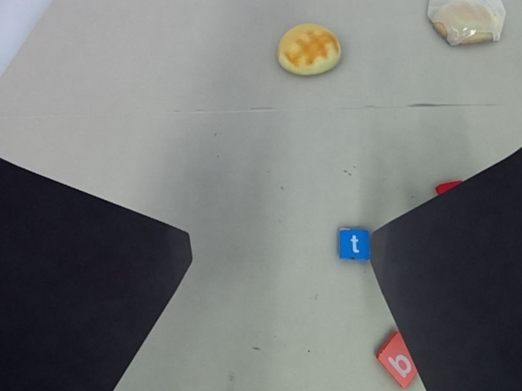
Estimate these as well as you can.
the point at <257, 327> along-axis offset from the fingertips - 12.1 centimetres
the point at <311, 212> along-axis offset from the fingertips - 20.5 centimetres
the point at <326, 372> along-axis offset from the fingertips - 9.5 centimetres
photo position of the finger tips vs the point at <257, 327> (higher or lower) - higher
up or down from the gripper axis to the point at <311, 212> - down
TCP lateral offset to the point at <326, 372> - 3.2 centimetres to the right
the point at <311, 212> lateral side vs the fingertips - right
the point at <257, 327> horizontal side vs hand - left
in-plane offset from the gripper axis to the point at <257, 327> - 3.4 centimetres to the left / 18.3 centimetres down
